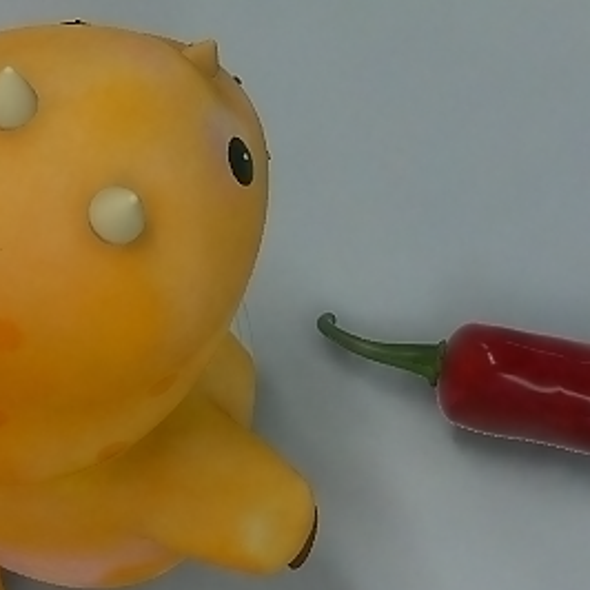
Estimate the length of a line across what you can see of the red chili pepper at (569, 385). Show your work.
Physical size ~ 3.7 cm
Opposite edges: (564, 448), (573, 339)
Size in the image = sqrt((573 - 564)**2 + (448 - 339)**2) = 109 px
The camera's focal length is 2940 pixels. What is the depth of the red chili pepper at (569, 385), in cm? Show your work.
Depth = focal length * physical size / size in the image = 2940 * 3.7 / 109 = 99.8 cm
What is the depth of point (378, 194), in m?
1.045
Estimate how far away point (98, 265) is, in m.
0.804
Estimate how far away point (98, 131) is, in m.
0.806
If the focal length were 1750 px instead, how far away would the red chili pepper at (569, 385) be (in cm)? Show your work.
Depth = focal length * physical size / size in the image = 1750 * 3.7 / 109 = 59.4 cm
